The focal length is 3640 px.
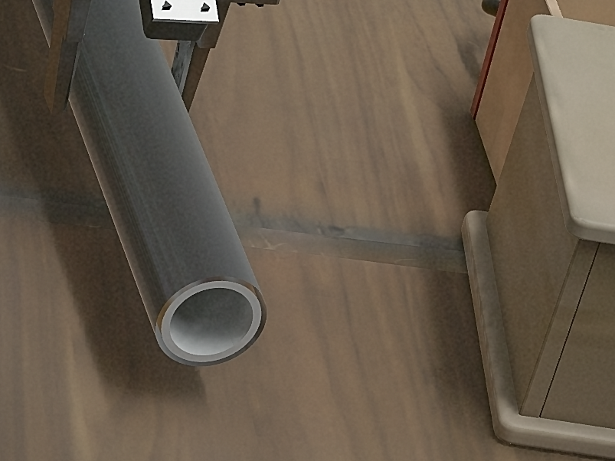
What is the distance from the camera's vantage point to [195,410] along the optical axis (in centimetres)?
141.6

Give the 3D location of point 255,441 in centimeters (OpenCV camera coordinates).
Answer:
(-2.0, 8.2, 140.9)

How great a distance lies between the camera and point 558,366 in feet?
4.702

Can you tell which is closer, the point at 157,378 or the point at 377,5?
the point at 157,378

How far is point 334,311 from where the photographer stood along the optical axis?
1.492m

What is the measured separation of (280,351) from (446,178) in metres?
0.167

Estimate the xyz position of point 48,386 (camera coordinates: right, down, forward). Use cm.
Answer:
(-10.0, 6.0, 140.7)

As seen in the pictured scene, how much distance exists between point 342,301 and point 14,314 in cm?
14.4

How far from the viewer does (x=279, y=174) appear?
5.136 ft

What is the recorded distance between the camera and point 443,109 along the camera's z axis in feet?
5.379

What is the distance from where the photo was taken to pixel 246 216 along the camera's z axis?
153.3cm

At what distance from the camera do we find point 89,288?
146.5 cm

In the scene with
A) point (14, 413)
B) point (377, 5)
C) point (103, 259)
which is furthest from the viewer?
point (377, 5)

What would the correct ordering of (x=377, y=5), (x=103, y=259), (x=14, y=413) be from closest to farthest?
(x=14, y=413)
(x=103, y=259)
(x=377, y=5)

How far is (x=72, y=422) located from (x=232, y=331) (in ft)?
0.236

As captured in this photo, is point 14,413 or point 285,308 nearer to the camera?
point 14,413

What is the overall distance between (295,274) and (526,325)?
10.7cm

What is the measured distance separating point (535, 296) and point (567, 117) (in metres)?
0.072

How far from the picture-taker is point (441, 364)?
1.479 m

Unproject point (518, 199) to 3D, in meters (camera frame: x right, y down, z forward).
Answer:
(0.087, -0.013, 1.503)

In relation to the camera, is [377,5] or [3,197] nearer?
[3,197]

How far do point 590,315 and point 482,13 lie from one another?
0.329m

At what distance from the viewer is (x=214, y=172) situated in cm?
155.5
